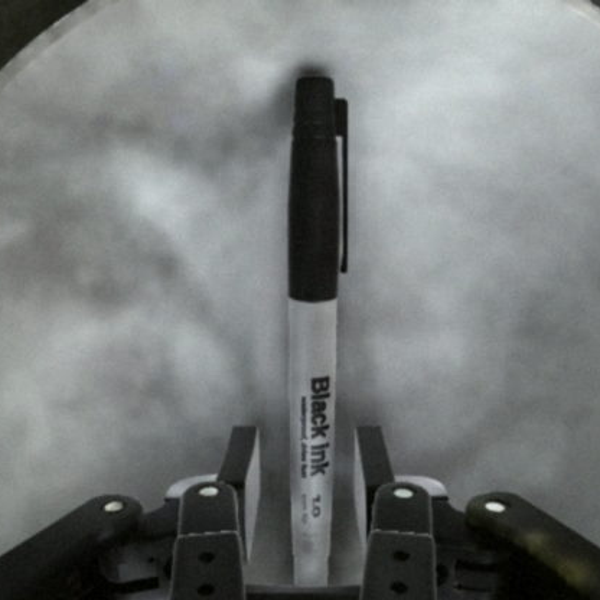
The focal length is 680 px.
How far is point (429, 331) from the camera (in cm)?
19.2
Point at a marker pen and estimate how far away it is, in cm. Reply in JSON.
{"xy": [307, 418], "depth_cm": 17.3}
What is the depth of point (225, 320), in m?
0.192
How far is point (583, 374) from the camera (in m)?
0.179
